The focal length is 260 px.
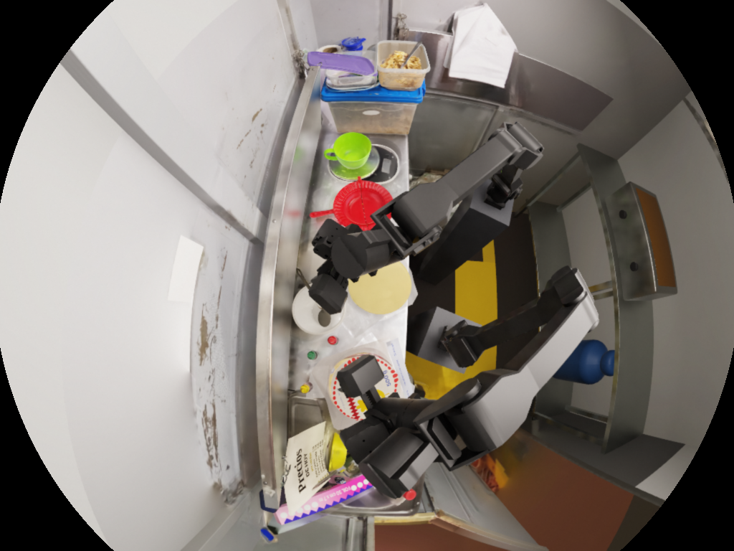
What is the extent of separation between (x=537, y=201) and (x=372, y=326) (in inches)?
67.18

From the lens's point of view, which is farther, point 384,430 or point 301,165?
point 301,165

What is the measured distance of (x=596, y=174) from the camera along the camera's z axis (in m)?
0.873

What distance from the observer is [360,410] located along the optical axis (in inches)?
20.92

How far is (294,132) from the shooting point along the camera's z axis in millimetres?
460

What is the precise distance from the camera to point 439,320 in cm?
64.9

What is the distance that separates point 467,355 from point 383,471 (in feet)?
1.088

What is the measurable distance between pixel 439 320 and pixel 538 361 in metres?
0.436

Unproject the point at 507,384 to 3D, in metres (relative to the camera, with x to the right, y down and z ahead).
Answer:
(0.132, 0.103, 0.204)

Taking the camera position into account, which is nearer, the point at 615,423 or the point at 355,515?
the point at 355,515

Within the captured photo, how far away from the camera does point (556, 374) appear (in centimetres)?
121.4

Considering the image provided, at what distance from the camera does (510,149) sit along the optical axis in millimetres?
303

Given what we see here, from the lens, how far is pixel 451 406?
0.210 metres

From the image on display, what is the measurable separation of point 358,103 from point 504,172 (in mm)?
448

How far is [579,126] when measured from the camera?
785mm

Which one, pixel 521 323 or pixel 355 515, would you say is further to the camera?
pixel 355 515

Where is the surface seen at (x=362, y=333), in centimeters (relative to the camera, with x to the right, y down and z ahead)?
(-1.2, 14.7, 64.4)

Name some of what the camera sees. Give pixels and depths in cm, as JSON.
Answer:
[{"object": "translucent plastic container", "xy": [385, 50], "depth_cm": 58.3}, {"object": "cream menu card", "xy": [297, 493], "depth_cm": 43.8}, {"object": "translucent storage box", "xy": [398, 115], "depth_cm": 68.2}, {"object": "green plastic cup", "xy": [353, 156], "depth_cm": 71.6}]
